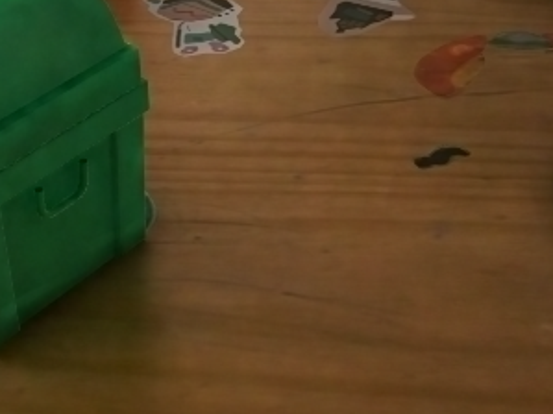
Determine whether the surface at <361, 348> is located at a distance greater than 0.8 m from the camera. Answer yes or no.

no

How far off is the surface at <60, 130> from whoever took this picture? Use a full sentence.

From the viewpoint of this photo, the surface at <60, 130> is 0.337 m away.

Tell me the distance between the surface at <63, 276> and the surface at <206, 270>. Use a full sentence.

The surface at <63, 276> and the surface at <206, 270> sit about 0.046 m from each other.

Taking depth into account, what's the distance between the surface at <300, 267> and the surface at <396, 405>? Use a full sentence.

The straight-line distance between the surface at <300, 267> and the surface at <396, 405> is 0.066 m.

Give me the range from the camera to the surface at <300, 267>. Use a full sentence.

The surface at <300, 267> appears at a camera distance of 0.386 m.

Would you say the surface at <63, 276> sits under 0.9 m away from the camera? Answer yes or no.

yes

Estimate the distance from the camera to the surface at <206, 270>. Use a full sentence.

In camera coordinates, the surface at <206, 270> has a depth of 0.385 m.

